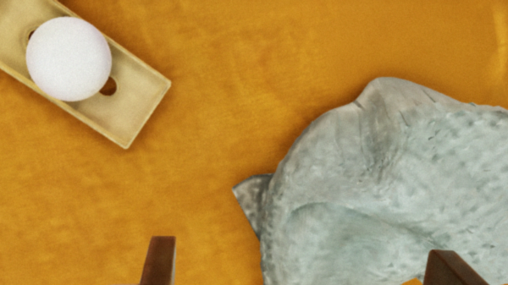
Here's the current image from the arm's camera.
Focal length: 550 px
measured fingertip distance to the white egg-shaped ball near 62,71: 13 centimetres
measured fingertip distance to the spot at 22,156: 16 centimetres
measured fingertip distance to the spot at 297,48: 13 centimetres
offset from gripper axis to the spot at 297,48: right 2 centimetres, up 6 centimetres
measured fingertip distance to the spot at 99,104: 14 centimetres
